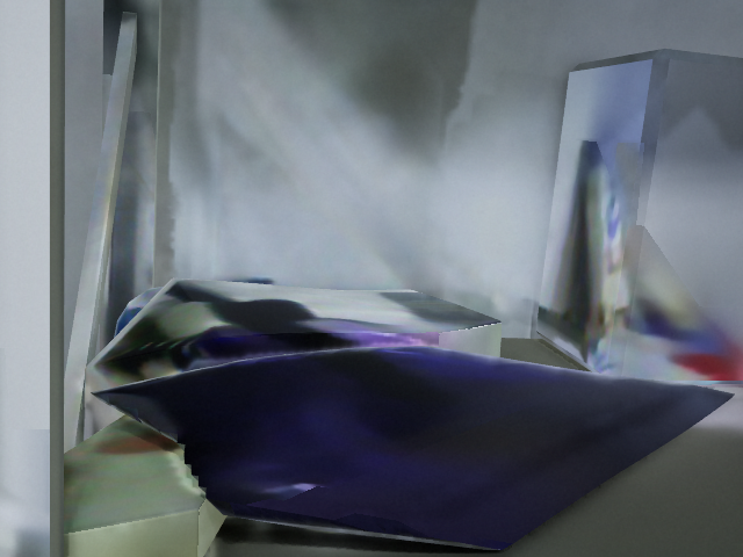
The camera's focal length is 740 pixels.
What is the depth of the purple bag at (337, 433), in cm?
47.8
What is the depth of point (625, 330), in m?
0.686
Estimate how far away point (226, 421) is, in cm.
41.0
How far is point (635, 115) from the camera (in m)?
0.670
